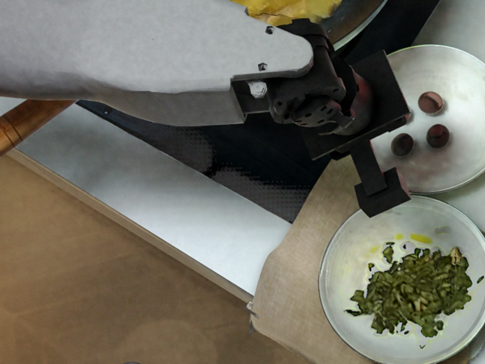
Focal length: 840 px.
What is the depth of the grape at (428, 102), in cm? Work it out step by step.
Physical span ~ 2.8 cm
Endpoints: (418, 102), (443, 102)
Span in pixels = 443 - 418 = 25 px
Distance = focal length * physical span / span in pixels = 840 * 2.8 / 25 = 94.1 cm
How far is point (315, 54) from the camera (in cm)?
64.4
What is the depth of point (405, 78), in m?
0.959
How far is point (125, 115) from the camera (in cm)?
102.9
